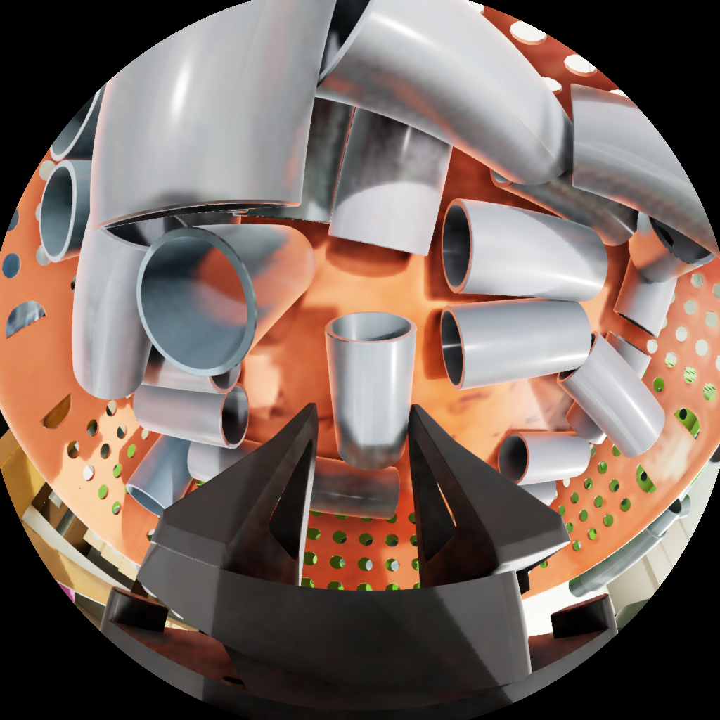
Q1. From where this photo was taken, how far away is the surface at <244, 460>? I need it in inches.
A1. Looks like 2.4 in.

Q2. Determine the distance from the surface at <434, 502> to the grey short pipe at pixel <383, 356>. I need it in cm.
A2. It's about 5.8 cm.

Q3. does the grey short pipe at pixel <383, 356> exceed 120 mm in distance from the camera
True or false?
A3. false

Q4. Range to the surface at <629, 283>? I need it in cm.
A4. The camera is 7.3 cm from the surface at <629, 283>.

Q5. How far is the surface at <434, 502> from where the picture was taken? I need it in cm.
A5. The camera is 8.4 cm from the surface at <434, 502>.

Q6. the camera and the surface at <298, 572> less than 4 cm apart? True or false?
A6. false

